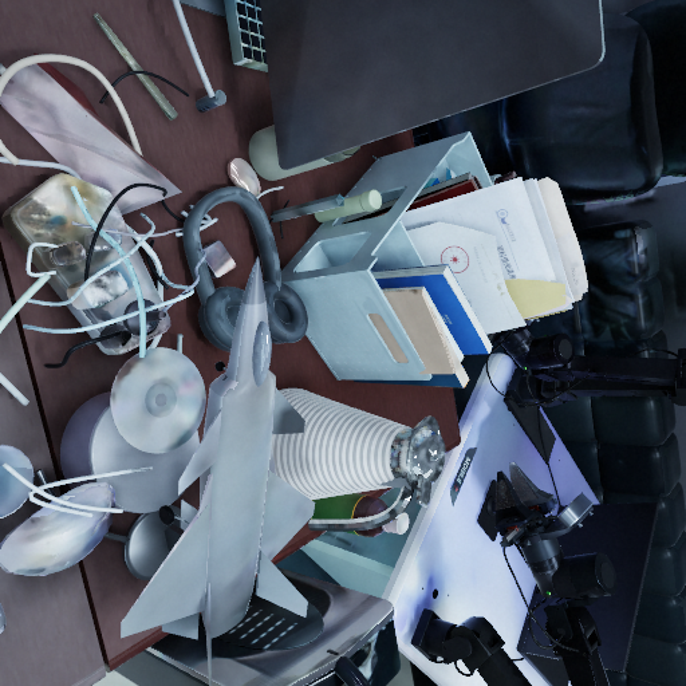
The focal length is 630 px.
Which is nearer to the camera, would you say: the desktop organizer at 334,295 or the disc at 180,374? Reply in plain English.
=> The nearer to the camera, of the desktop organizer at 334,295 and the disc at 180,374, is the disc.
Distance from the desktop organizer at 334,295 to the spot at pixel 681,224? A rough figure will do. Reply in plain English.
=> The direct distance between the spot at pixel 681,224 and the desktop organizer at 334,295 works out to 160 cm.
What's the front-to-back distance from the dark grey headphones at 295,319 to the spot at pixel 584,244, relative to the camera? A rough figure will do. Reply in plain English.
=> The camera's distance to the spot at pixel 584,244 is greater than its distance to the dark grey headphones at 295,319 by 104 cm.
